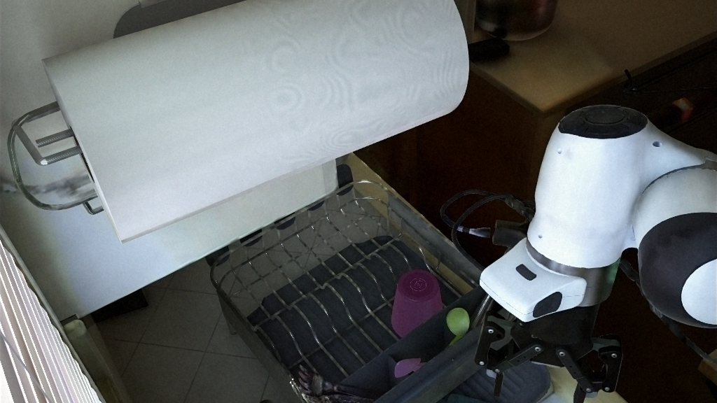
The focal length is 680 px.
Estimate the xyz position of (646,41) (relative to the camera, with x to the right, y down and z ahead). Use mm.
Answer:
(662, -368, 1562)

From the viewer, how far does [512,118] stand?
1.614 m

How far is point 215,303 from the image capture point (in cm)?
110.8

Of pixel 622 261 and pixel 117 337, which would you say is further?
pixel 117 337

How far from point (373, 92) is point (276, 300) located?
0.639 meters

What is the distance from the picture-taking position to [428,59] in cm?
49.7

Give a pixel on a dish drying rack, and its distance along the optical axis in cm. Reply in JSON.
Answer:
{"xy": [463, 271], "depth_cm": 102.5}

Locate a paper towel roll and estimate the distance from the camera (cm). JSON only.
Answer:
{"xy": [225, 134], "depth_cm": 43.8}

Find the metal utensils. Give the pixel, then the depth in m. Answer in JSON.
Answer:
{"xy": [316, 390], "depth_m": 0.782}

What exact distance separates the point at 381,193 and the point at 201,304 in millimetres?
381

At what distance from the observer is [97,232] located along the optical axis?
0.631 metres

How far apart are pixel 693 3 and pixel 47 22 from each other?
1.618m

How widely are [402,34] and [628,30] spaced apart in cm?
130.0

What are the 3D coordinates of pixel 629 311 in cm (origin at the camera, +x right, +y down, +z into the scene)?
(85.9, 34.9, 215.2)

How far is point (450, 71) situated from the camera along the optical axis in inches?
20.12

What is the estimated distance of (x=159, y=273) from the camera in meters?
0.703

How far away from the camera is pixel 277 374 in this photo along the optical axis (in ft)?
2.935

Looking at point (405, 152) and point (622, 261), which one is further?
point (405, 152)

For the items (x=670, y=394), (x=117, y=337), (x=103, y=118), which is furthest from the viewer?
(x=670, y=394)

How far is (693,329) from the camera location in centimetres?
209.0

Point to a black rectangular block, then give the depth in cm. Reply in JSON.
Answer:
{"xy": [495, 43], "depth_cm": 155.0}
